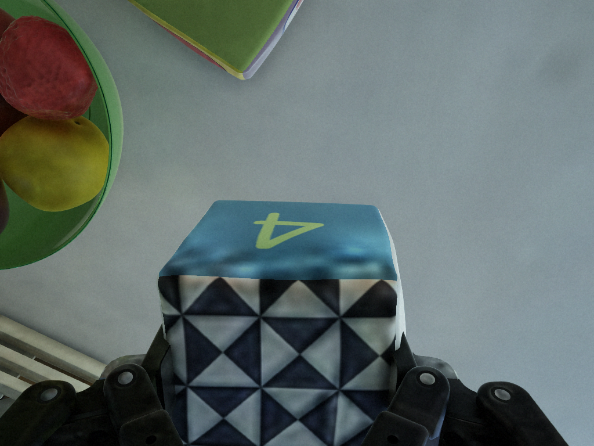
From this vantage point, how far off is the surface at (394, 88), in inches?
Approximately 11.2 in

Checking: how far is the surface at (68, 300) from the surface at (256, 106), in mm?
Approximately 207 mm

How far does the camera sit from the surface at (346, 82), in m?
Approximately 0.283 m

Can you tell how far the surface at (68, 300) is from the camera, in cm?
Approximately 33.6 cm

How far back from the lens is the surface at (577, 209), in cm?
Approximately 31.8 cm

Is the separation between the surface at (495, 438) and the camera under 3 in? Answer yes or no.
No

